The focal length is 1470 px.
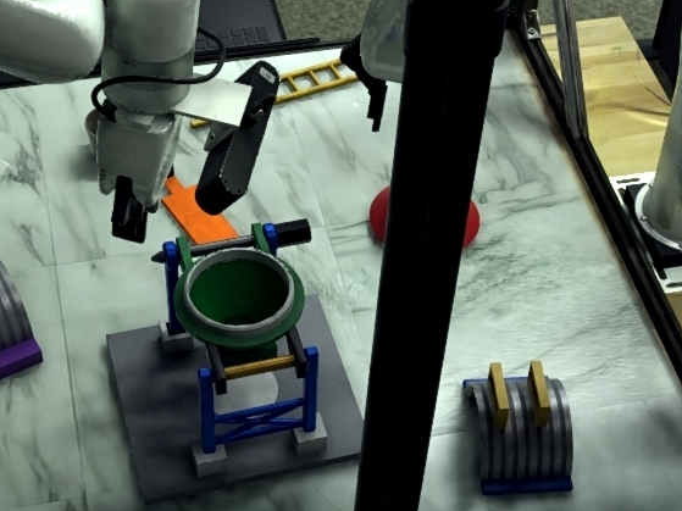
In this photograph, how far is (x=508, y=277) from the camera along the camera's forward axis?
64.28 inches

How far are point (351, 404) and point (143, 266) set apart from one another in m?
0.299

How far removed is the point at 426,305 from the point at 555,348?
2.407ft

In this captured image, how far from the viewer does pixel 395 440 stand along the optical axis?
3.156 feet

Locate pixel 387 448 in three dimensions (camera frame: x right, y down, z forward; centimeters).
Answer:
(3.0, 12.5, 95.5)

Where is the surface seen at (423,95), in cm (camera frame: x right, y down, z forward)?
(4.1, -8.0, 73.1)

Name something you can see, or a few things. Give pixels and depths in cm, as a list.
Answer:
- hopper (223,284): 143.0 cm
- curved wall panel (541,457): 143.5 cm
- ladder (351,79): 183.7 cm
- grey rod (288,233): 145.4 cm

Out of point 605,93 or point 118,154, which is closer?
point 118,154

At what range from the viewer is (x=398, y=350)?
880mm

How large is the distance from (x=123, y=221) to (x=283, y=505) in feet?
1.066

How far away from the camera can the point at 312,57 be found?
1.874 metres

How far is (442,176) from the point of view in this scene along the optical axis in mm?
783

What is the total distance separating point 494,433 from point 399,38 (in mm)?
393

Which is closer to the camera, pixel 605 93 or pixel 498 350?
pixel 498 350

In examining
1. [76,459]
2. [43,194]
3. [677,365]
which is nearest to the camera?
[76,459]

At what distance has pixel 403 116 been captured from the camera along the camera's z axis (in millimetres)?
748

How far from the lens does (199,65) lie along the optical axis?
185.7 centimetres

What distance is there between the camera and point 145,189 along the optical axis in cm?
129.7
